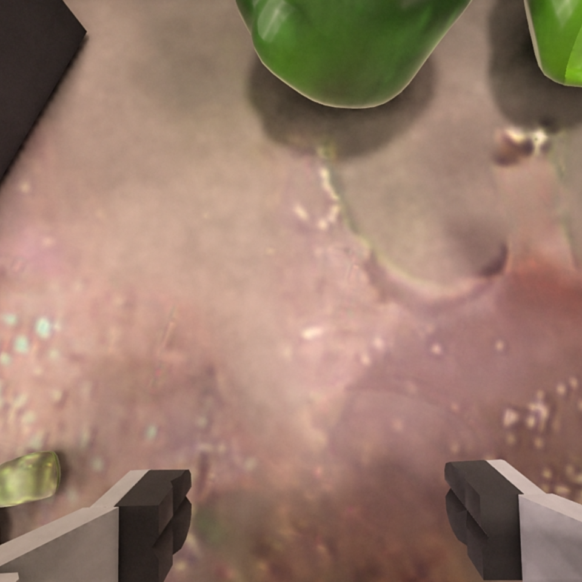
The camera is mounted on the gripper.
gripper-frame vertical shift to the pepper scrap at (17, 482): Down by 3.1 centimeters.
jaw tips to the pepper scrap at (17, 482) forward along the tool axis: 5.9 centimeters.
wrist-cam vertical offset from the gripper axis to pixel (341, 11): Up by 15.4 centimeters.
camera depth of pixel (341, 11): 10.7 centimeters.
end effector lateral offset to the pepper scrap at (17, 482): Left by 13.7 centimeters.
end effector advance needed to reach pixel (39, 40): 6.3 centimeters.
